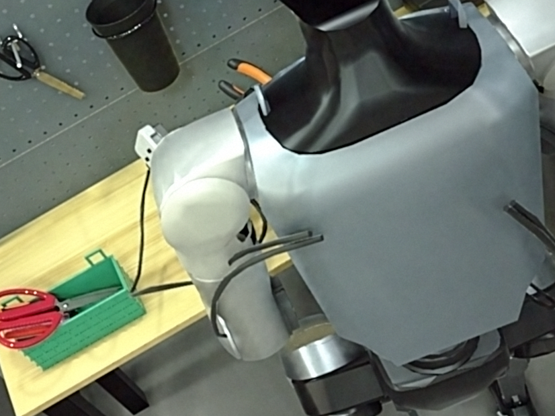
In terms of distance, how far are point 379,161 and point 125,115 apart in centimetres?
67.1

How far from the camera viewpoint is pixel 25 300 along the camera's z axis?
1.111 meters

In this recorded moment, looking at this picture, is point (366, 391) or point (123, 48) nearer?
point (366, 391)

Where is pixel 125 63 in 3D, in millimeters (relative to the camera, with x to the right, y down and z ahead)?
(-184, -175, 951)

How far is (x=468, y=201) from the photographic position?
58.3cm

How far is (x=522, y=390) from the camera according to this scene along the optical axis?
1.395 m

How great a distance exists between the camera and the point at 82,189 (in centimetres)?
119.8

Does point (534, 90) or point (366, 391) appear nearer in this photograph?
point (534, 90)

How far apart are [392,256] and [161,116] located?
647mm

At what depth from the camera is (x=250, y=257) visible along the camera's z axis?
63.7 cm

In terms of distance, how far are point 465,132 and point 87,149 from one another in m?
0.730

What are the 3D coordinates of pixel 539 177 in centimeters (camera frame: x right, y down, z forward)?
(19.5, -2.3, 60.7)

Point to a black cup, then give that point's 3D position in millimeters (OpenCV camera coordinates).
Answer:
(146, 66), at (-158, -171, 950)

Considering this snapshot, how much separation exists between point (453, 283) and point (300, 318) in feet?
3.408

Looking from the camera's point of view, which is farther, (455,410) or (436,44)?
(455,410)

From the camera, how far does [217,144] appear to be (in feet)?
1.867

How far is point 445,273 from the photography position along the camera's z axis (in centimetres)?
63.7

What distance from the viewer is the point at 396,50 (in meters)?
0.516
